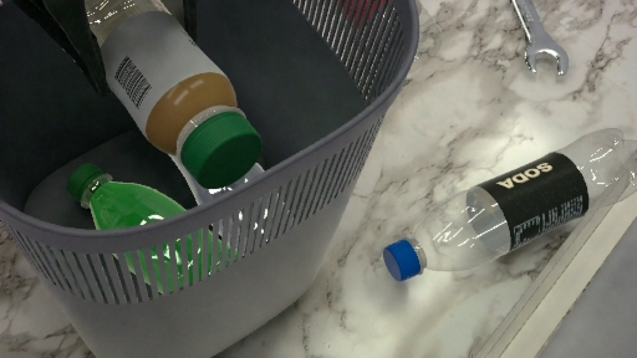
| distance from camera to the silver wrench located at column 534, row 27 | 840 mm |
| distance from camera to the plastic soda bottle located at column 465, row 223 | 674 mm |
| distance from camera to the spot at column 127, row 32 | 467 mm |
| distance from camera to the spot at column 316, row 60 | 592 mm |
